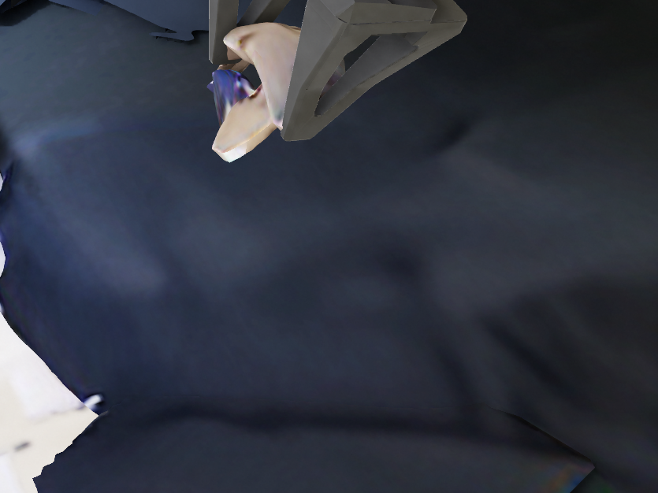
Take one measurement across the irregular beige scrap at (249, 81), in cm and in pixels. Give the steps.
Physical span ≈ 5.4 cm
Opposite edges: (235, 159), (260, 22)
Span in the image = √((260 - 235)² + (159 - 22)²) = 139 px
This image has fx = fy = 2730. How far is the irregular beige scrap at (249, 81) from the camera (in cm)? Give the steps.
Distance = focal length · physical span / span in the image = 2730 · 5.4 / 139 = 106.1 cm
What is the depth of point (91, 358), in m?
1.107
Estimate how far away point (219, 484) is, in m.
1.059
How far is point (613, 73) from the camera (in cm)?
117.2
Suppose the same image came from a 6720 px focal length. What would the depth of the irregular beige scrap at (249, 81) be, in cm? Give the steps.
Distance = focal length · physical span / span in the image = 6720 · 5.4 / 139 = 261.1 cm
